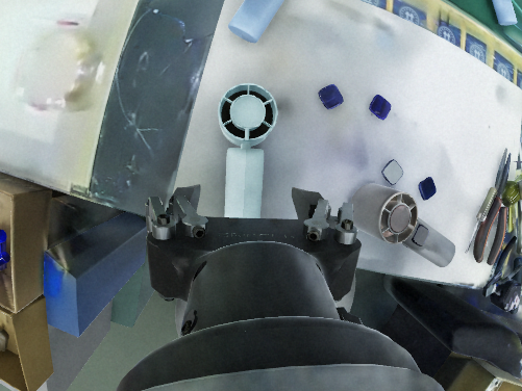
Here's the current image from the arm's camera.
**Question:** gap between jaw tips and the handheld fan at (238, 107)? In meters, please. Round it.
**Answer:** The fingertips are 0.07 meters from the handheld fan at (238, 107).

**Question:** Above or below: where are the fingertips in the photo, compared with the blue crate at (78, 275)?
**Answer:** The fingertips appear above the blue crate at (78, 275) in the photo.

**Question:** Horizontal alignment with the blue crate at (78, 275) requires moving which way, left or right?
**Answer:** Left, that's it.

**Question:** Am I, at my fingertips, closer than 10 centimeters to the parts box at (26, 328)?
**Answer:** no

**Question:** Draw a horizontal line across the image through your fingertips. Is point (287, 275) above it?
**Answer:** No.

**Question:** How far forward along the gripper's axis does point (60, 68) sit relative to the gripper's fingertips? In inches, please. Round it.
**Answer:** I'd say 4 inches.

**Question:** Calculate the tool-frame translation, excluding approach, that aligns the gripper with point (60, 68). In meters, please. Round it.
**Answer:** Aligning the claw with point (60, 68) in the tool frame takes 0.22 meters left and 0.12 meters up.

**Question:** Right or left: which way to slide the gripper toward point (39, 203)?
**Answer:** Left, judging by the image.

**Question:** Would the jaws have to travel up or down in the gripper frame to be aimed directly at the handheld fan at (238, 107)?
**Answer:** To aim directly at the handheld fan at (238, 107), the end effector must shift, in its own frame, up.

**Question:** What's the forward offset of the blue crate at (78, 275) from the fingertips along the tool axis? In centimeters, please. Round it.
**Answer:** 9 centimeters or so.

